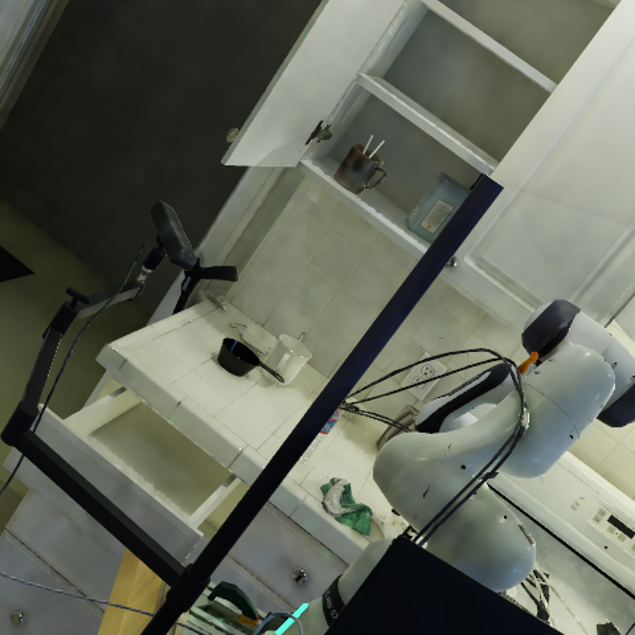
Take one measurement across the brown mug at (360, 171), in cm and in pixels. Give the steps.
Real span: about 10.1 cm
Opposite edges: (342, 159), (379, 183)
Span in the image = sqrt((379 - 342)^2 + (183 - 159)^2) = 44 px
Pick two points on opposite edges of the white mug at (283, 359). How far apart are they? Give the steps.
Real span: about 12.4 cm
Opposite edges: (268, 379), (299, 341)
Span in the image = sqrt((299 - 268)^2 + (379 - 341)^2) = 49 px
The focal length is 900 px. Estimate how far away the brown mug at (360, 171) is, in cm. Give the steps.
Distance from the camera = focal length * real span / span in the image = 900 * 10.1 / 44 = 206.6 cm
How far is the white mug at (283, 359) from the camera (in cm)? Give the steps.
Distance from the camera = focal length * real span / span in the image = 900 * 12.4 / 49 = 227.8 cm
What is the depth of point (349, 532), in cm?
176.4
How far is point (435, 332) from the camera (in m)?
2.26
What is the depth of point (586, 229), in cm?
182.1
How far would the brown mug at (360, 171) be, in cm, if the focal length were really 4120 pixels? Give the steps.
Distance from the camera = focal length * real span / span in the image = 4120 * 10.1 / 44 = 945.7 cm
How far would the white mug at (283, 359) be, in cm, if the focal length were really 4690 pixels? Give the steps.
Distance from the camera = focal length * real span / span in the image = 4690 * 12.4 / 49 = 1186.9 cm
